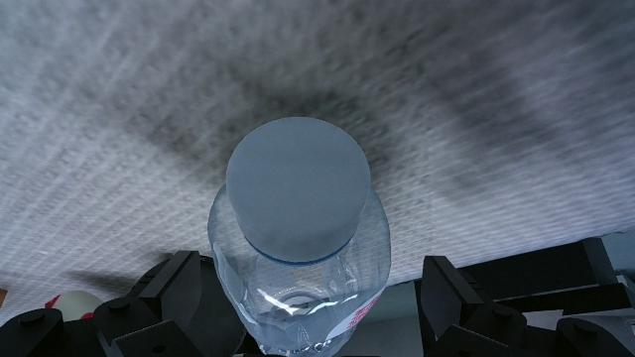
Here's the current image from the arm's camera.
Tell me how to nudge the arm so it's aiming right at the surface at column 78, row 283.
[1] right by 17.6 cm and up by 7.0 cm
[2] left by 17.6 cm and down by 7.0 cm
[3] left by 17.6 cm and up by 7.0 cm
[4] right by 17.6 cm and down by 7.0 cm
2

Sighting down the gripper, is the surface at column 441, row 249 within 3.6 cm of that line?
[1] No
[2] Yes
1

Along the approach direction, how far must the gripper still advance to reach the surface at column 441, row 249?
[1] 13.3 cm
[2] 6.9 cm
2

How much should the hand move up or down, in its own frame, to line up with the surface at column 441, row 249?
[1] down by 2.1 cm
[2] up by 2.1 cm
1

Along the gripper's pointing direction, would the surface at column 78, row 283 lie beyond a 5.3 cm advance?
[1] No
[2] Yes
2

